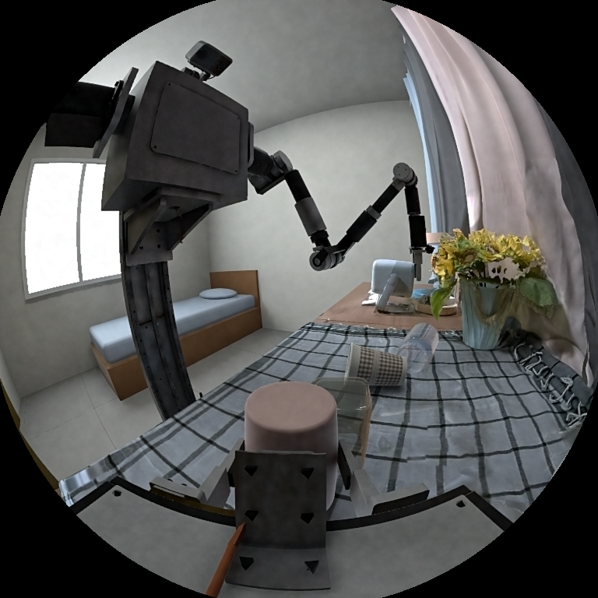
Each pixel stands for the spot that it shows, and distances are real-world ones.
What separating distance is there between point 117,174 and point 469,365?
73.9cm

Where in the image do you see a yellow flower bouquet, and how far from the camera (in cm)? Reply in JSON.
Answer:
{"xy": [468, 258], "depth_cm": 33.1}

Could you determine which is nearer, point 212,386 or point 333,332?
point 333,332

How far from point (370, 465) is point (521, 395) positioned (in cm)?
29.9

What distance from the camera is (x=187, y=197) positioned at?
327 millimetres

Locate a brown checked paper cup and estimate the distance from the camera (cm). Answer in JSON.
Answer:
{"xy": [373, 364], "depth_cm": 30.0}

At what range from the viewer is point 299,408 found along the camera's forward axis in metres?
0.12

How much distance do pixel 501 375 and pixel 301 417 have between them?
42.4 centimetres

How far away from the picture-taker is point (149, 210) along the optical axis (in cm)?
31.6

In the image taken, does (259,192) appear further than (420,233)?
Yes

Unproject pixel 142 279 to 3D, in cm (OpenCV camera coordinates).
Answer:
(-44.0, -5.6, 49.0)

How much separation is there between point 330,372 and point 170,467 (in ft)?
1.01

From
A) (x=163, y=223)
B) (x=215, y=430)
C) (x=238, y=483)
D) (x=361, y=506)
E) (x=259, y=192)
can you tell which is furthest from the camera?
(x=259, y=192)

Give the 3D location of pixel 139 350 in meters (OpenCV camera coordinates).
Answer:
(-0.435, 0.139, 0.460)

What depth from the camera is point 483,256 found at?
296mm

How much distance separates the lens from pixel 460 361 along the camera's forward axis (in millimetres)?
345

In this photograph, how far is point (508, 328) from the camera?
1.223 feet

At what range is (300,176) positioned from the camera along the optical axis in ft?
2.07

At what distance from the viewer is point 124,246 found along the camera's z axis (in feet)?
1.28

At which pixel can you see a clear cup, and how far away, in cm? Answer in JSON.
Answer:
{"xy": [415, 343], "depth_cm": 32.2}
